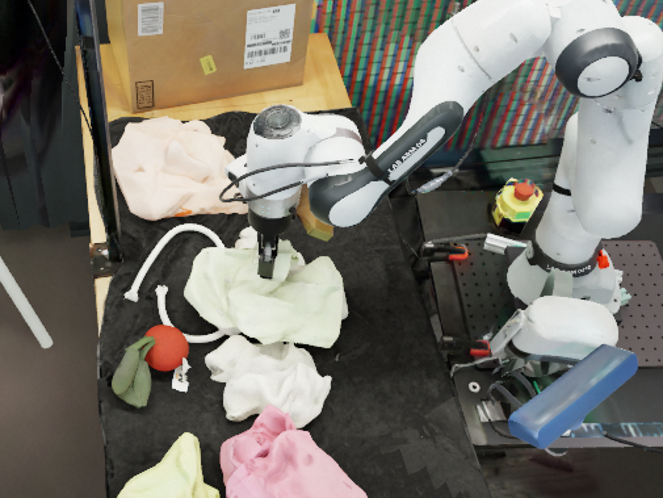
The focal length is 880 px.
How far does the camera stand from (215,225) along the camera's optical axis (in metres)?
1.72

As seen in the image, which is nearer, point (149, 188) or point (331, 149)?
point (331, 149)

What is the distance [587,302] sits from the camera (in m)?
1.53

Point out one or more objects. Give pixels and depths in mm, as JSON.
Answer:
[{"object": "white towel", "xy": [278, 362], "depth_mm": 1500}, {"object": "white rope", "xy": [131, 292], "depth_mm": 1580}]

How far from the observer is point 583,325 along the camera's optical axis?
4.935ft

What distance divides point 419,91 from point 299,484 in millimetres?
630

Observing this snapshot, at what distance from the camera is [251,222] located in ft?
4.70

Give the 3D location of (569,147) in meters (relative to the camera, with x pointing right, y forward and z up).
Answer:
(0.403, 1.518, 0.172)

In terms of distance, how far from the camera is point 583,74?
1180 millimetres

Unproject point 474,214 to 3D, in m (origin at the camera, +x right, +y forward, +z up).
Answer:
(0.310, 1.929, 0.074)

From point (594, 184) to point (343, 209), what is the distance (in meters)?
0.43

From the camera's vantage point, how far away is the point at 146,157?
1.74 meters

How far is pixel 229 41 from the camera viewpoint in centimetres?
181.4

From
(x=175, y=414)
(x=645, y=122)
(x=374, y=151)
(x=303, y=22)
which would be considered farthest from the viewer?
(x=303, y=22)

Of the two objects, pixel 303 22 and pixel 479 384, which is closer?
pixel 479 384

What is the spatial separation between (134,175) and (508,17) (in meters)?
0.83

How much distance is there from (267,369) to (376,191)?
1.305ft

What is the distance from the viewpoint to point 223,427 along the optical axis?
1.46m
